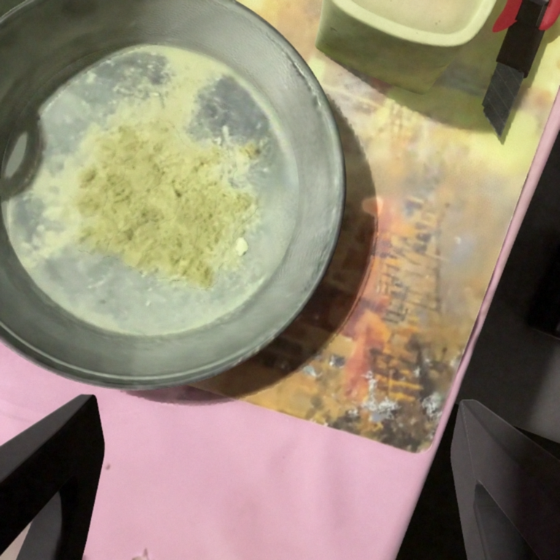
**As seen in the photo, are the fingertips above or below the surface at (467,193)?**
below

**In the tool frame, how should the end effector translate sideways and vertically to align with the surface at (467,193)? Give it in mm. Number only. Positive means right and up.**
+122, -75

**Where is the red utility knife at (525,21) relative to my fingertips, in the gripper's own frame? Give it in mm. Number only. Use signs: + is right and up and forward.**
+151, +29, +339

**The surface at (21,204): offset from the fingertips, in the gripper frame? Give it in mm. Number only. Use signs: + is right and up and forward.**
-168, -71, +274

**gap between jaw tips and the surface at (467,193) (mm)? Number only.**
341

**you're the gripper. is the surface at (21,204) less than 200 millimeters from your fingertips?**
no

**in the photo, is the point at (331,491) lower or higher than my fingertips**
lower

